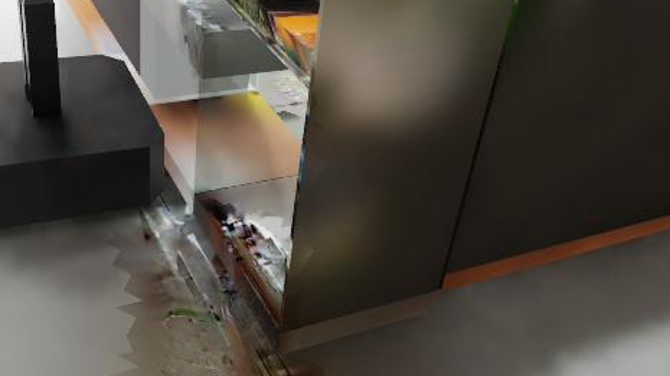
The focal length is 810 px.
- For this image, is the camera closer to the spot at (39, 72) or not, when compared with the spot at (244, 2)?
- Nope.
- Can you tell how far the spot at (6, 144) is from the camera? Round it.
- 224 cm.
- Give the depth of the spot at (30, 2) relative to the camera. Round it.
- 219 cm.
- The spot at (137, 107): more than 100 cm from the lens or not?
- Yep.
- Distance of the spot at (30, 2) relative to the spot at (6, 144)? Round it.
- 40 cm.
